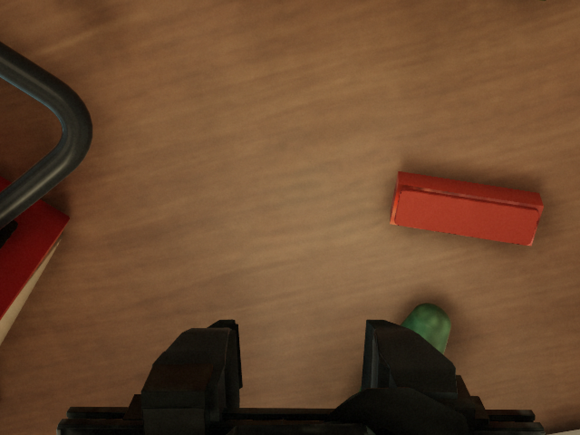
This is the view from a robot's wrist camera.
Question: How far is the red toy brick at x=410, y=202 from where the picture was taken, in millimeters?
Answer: approx. 257 millimeters

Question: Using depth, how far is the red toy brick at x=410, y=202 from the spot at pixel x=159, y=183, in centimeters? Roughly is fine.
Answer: approx. 9 centimeters

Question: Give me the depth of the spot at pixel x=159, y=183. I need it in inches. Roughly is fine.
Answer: approx. 11 inches

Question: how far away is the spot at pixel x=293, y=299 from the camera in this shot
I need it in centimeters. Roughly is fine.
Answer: approx. 30 centimeters

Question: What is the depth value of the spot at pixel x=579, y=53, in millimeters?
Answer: approx. 239 millimeters

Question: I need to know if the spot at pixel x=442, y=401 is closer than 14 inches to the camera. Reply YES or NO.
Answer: YES

